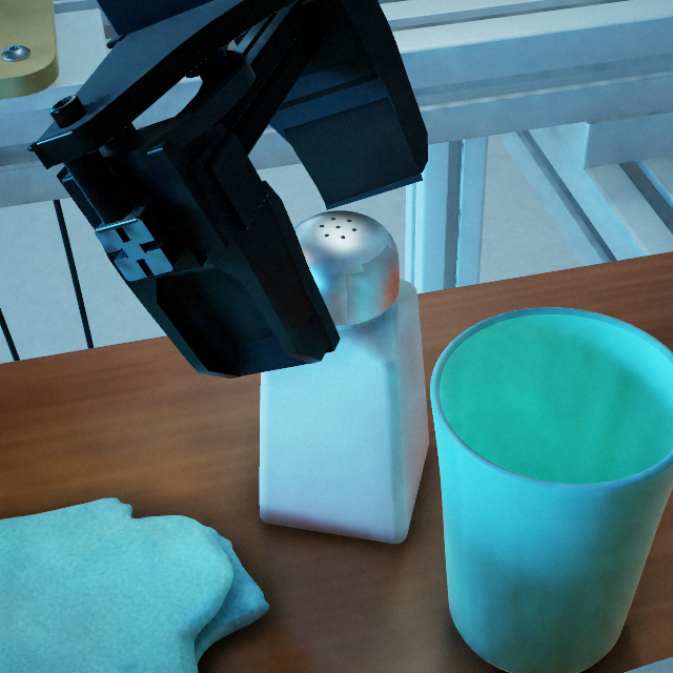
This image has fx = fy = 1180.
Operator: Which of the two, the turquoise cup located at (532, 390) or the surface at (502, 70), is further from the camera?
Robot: The surface at (502, 70) is deeper.
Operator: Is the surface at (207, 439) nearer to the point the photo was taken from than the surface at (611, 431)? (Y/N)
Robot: N
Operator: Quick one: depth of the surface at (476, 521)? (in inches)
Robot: The camera is 8.6 in from the surface at (476, 521).
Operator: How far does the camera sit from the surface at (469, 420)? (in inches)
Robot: It's roughly 9.5 in from the lens.
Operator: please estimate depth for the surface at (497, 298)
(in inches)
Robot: About 13.5 in.
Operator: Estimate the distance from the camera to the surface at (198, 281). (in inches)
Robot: Looks like 8.4 in.
